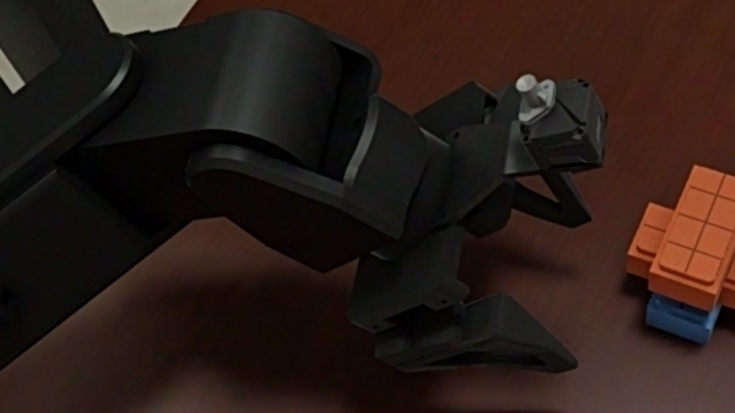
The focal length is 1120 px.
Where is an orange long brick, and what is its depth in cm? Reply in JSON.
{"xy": [677, 266], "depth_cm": 51.4}
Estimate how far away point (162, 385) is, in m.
0.59
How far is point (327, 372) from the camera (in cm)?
57.7
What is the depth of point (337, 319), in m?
0.59
